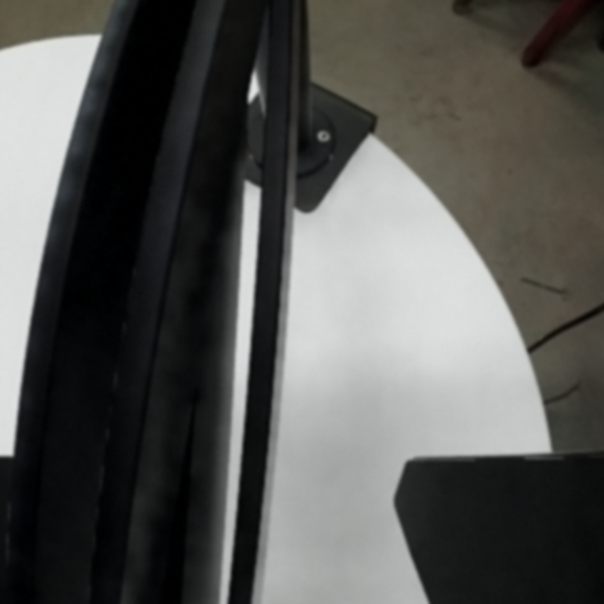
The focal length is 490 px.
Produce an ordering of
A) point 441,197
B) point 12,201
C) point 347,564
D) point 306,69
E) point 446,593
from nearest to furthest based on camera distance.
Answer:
point 446,593 → point 306,69 → point 347,564 → point 12,201 → point 441,197

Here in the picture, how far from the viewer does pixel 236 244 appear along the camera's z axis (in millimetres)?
122

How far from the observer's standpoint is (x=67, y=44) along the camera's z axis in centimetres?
33.0

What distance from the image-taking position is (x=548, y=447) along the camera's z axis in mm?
284

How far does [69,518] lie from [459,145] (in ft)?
3.709

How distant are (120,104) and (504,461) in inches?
2.66

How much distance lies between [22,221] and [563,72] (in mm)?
1294

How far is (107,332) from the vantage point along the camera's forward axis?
0.220 feet

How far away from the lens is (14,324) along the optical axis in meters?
0.300

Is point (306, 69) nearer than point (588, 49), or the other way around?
point (306, 69)

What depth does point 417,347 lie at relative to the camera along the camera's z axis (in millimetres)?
293

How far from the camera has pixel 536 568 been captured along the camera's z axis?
0.045 m

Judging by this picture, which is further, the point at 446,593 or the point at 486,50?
the point at 486,50

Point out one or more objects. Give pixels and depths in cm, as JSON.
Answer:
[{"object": "black metal stand", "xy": [140, 152], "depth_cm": 6.9}]

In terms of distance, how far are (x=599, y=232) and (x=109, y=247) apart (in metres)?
1.214

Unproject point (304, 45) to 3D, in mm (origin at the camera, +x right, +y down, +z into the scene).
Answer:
(5, -113, 195)

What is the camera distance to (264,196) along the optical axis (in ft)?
0.264

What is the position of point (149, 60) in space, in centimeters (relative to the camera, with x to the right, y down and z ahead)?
(-2.1, -3.8, 6.6)
